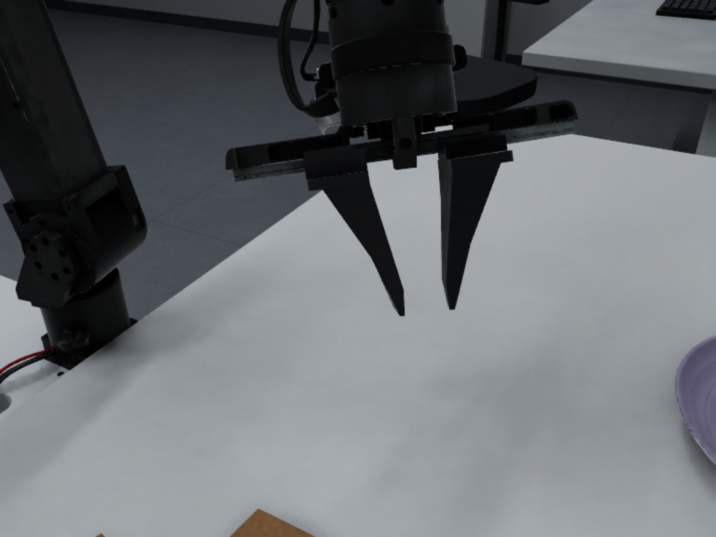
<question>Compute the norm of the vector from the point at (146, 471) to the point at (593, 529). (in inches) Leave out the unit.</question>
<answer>10.3</answer>
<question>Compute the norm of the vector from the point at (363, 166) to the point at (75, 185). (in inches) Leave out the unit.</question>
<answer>9.0</answer>
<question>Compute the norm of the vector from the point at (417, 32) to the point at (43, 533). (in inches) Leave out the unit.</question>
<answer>12.9</answer>
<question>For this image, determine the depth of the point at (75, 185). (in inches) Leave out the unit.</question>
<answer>17.6</answer>
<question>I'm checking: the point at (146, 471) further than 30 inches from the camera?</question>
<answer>no</answer>
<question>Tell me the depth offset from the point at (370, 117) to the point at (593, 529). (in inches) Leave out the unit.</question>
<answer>2.5</answer>
